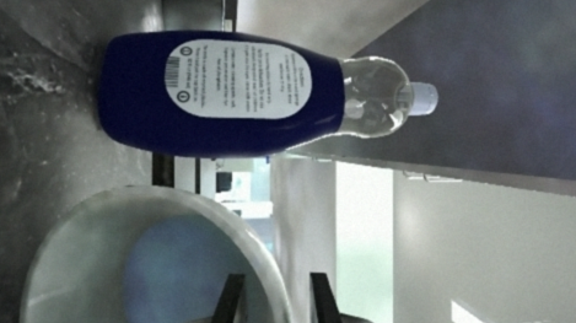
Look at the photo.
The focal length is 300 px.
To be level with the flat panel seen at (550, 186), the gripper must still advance 22.8 cm.
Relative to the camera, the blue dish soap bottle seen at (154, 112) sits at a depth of 20.2 cm.
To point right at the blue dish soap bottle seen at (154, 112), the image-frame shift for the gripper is up.
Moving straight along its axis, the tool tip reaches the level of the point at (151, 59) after 9.1 cm.
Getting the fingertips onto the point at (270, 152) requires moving 0.9 cm left, 5.5 cm up and 10.9 cm forward.
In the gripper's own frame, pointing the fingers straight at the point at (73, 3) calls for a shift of 12.0 cm left and 14.4 cm up.
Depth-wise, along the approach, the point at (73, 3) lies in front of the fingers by 5.2 cm.
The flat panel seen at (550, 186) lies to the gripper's right.
